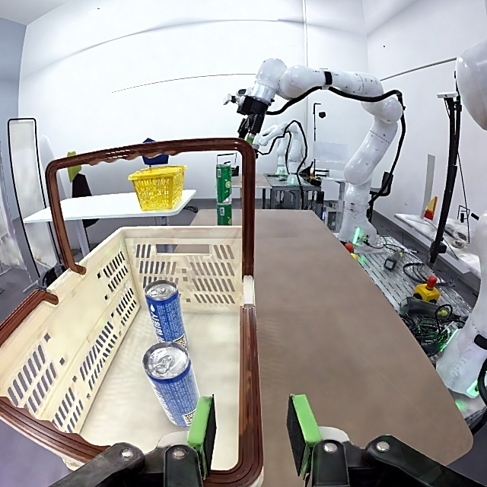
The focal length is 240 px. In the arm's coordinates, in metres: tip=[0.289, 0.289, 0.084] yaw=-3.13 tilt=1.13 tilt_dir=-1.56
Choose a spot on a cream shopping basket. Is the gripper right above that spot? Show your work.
Cream shopping basket: at (71, 338)
Spot straight below the gripper: (251, 415)
Offset right in the picture ≈ -0.235 m
Offset up in the picture ≈ 0.114 m
Picture right, in the arm's axes = (cos(yaw), sin(yaw)) = (cos(-3.13), sin(-3.13)) = (-1.000, -0.012)
Picture up, in the arm's axes = (-sin(yaw), cos(yaw)) = (0.012, -1.000)
Move = offset right × picture right + offset up × picture up = -0.235 × (-1.000, -0.012) + 0.114 × (0.012, -1.000) = (0.236, -0.111) m
New position = tip + move = (0.289, 0.289) + (0.236, -0.111) = (0.525, 0.178) m
Distance to move = √(0.236² + (-0.111)²) = 0.261 m
Lined up (within 0.02 m)? 0.261 ≥ 0.02, so no
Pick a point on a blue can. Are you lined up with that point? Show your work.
Blue can: at (164, 299)
Spot straight below the gripper: (251, 415)
Offset right in the picture ≈ -0.116 m
Offset up in the picture ≈ 0.200 m
Picture right, in the arm's axes = (cos(yaw), sin(yaw)) = (cos(-3.13), sin(-3.13)) = (-1.000, -0.012)
Picture up, in the arm's axes = (-sin(yaw), cos(yaw)) = (0.012, -1.000)
Move = offset right × picture right + offset up × picture up = -0.116 × (-1.000, -0.012) + 0.200 × (0.012, -1.000) = (0.118, -0.199) m
New position = tip + move = (0.289, 0.289) + (0.118, -0.199) = (0.407, 0.090) m
Distance to move = √(0.118² + (-0.199)²) = 0.231 m
Lined up (within 0.02 m)? 0.231 ≥ 0.02, so no
